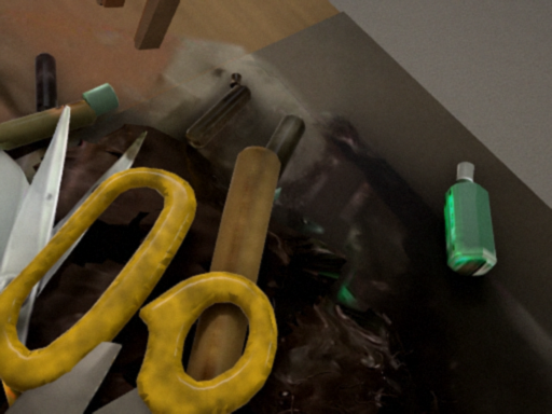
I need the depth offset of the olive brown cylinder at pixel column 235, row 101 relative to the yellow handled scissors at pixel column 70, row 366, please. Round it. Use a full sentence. The camera's distance to the olive brown cylinder at pixel column 235, row 101 is greater than its distance to the yellow handled scissors at pixel column 70, row 366 by 6 inches.
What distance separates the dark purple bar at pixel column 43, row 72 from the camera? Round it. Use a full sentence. The depth of the dark purple bar at pixel column 43, row 72 is 14 inches.
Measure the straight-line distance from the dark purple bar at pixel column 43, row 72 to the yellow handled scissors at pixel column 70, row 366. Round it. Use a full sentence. The segment joining the dark purple bar at pixel column 43, row 72 and the yellow handled scissors at pixel column 70, row 366 has a length of 8 inches.
